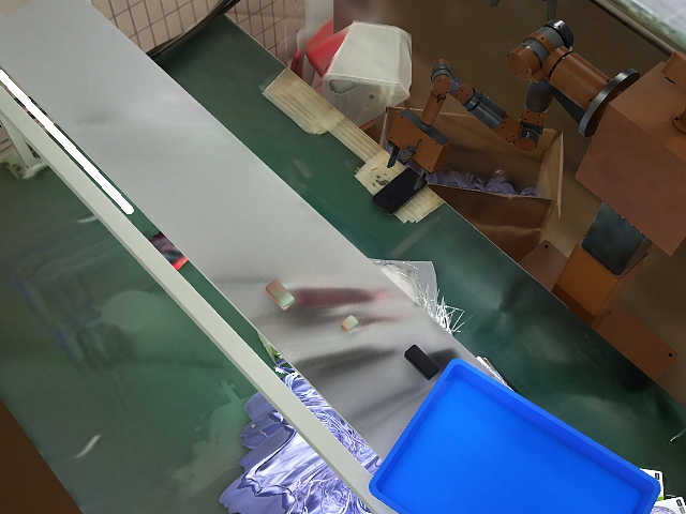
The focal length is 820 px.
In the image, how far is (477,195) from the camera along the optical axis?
2641 mm

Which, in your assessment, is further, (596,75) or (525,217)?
(525,217)

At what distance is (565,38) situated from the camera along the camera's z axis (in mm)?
1797

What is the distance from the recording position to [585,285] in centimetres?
209.7

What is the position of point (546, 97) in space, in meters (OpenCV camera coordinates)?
(0.493, -0.387, 1.998)

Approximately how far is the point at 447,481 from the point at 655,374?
4.364ft

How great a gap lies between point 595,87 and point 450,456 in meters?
0.82

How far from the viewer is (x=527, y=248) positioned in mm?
2878

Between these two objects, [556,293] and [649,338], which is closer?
[556,293]

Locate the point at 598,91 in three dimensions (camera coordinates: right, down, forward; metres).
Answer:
(0.533, -0.345, 1.716)

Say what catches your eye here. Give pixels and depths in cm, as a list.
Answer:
- black phone (400,190): 227.6 cm

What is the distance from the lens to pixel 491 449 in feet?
4.91

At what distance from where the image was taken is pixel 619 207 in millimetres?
1787

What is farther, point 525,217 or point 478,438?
point 525,217

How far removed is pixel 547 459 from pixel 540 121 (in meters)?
0.95

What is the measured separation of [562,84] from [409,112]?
0.46m

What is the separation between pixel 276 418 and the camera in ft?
6.07

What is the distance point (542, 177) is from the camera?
293.8cm
